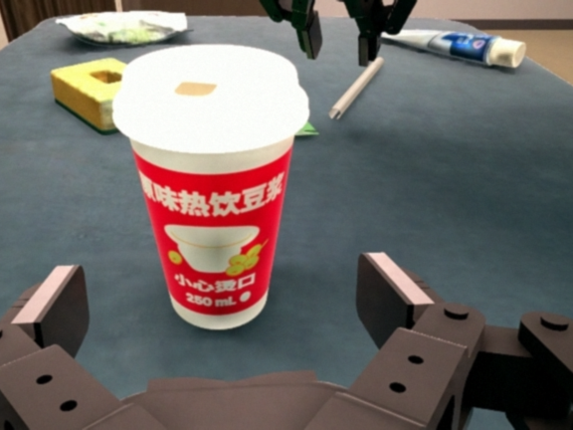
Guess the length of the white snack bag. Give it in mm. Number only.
165

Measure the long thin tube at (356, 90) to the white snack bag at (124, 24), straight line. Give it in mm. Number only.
338

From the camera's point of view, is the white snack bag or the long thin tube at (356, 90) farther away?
white snack bag

